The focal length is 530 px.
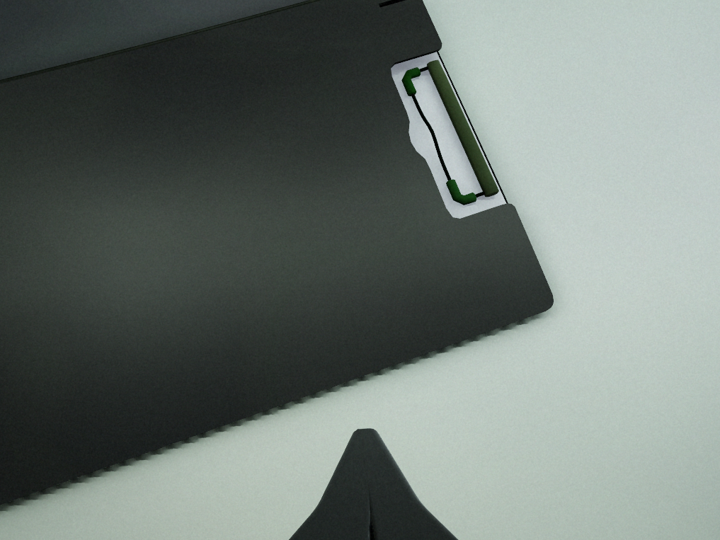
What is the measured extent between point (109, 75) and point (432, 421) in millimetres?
272

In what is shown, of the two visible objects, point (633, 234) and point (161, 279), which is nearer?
point (161, 279)

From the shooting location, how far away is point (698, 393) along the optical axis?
0.916 ft

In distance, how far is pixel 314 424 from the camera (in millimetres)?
274

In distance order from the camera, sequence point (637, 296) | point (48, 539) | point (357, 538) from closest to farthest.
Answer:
1. point (357, 538)
2. point (48, 539)
3. point (637, 296)

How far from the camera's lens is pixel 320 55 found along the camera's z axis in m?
0.322

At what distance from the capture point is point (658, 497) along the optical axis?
0.863 feet

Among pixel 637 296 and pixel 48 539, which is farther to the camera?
pixel 637 296

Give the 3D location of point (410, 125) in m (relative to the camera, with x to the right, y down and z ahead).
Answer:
(0.030, -0.087, 0.319)

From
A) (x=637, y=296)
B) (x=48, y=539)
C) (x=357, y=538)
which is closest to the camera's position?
(x=357, y=538)

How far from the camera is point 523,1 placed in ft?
1.195

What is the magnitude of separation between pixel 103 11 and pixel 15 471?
275 millimetres

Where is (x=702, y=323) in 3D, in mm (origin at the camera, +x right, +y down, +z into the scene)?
(188, 30, 291)

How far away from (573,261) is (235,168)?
0.200m

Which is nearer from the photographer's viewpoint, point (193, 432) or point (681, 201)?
point (193, 432)

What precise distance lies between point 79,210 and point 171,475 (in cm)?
15.1

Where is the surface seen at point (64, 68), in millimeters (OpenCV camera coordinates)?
(-175, -119, 313)

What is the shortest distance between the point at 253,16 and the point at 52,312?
209 mm

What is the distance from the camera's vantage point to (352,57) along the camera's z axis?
0.322 m

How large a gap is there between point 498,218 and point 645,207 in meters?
0.093

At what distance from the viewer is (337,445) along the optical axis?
271 mm

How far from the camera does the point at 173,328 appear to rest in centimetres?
27.8

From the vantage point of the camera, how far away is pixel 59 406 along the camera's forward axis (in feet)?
0.875
